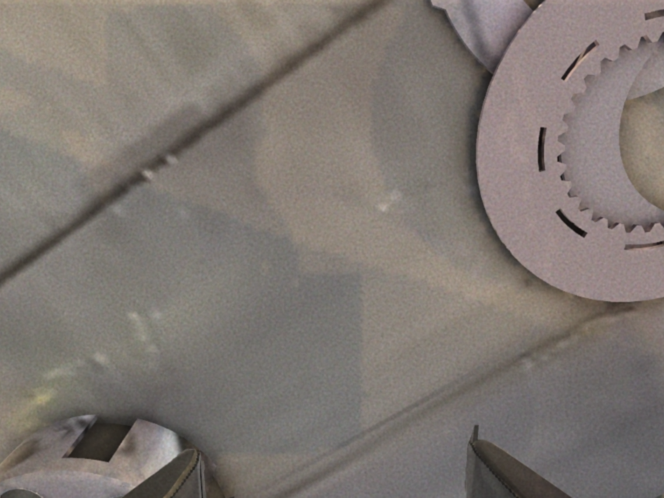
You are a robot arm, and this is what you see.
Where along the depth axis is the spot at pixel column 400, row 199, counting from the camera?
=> About 6 inches
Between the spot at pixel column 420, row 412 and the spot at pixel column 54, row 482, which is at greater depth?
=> The spot at pixel column 420, row 412
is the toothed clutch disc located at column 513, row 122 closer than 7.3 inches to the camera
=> Yes
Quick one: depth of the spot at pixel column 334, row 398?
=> About 7 inches
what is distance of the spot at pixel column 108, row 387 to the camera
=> About 7 inches
